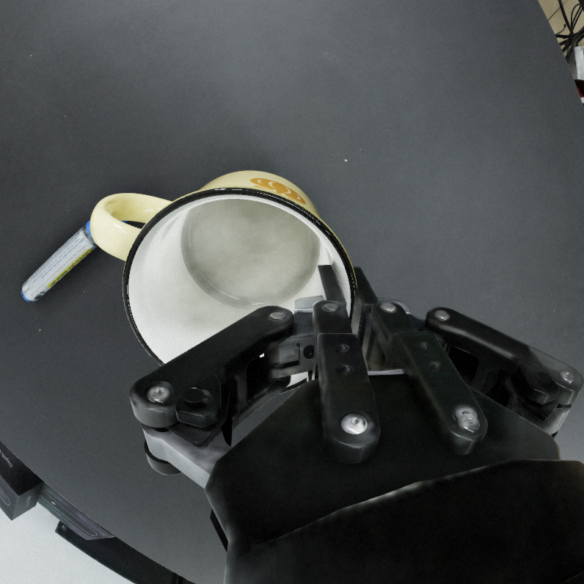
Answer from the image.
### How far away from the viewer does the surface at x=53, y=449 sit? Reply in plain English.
That's 13.3 in.

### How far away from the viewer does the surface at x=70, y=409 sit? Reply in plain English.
That's 12.3 in.

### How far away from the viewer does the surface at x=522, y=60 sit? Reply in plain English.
That's 8.2 in.

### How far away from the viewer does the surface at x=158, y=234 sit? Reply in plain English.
That's 5.6 in.

